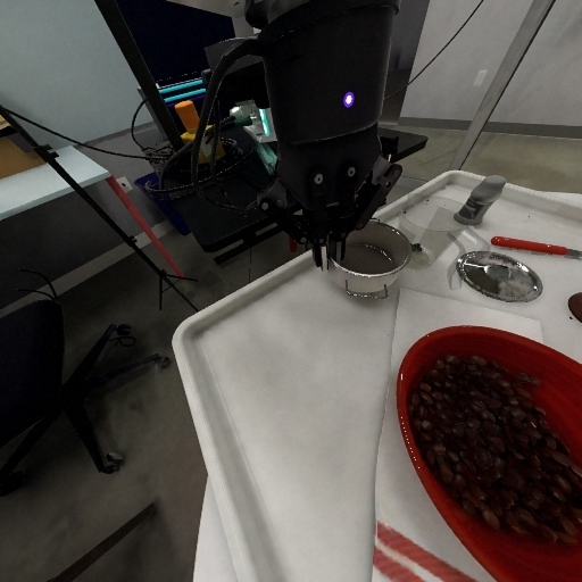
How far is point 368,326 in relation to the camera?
24.5cm

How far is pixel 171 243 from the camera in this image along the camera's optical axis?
1664 millimetres

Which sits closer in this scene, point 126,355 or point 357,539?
point 357,539

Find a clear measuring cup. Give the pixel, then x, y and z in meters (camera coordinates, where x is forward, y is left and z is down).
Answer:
(416,221), at (0.291, -0.199, -0.111)

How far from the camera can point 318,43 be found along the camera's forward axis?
86mm

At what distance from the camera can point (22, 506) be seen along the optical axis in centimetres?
73.0

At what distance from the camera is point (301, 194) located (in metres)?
0.15

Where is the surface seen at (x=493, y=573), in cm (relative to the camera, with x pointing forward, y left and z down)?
(9.6, -10.6, 14.8)

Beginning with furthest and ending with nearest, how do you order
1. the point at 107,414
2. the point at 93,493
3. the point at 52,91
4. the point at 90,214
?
the point at 90,214
the point at 52,91
the point at 107,414
the point at 93,493

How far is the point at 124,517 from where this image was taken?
0.68 m

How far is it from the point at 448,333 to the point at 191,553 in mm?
1060

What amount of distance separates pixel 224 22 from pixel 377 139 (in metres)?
0.87

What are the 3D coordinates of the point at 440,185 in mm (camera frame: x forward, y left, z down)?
(406, -331, -233)

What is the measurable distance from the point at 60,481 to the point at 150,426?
0.36 meters

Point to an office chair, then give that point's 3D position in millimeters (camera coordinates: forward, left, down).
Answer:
(41,326), at (648, 881, 126)

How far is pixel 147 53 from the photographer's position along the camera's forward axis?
0.52 metres

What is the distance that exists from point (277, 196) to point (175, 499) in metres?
1.10

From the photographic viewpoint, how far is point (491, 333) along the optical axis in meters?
0.17

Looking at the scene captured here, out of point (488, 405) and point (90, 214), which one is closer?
point (488, 405)
